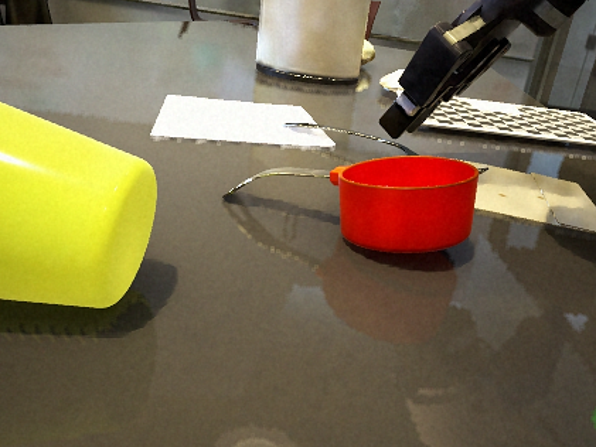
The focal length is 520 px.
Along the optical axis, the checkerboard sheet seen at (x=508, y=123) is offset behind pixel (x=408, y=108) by 22.3 centimetres.
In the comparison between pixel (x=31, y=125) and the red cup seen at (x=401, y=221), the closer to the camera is pixel (x=31, y=125).
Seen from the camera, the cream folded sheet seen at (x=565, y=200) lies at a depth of 38.9 centimetres.
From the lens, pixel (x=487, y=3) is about 33.4 centimetres away.
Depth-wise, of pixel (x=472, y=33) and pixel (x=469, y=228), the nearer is pixel (x=469, y=228).
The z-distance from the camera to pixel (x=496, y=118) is 62.8 centimetres.
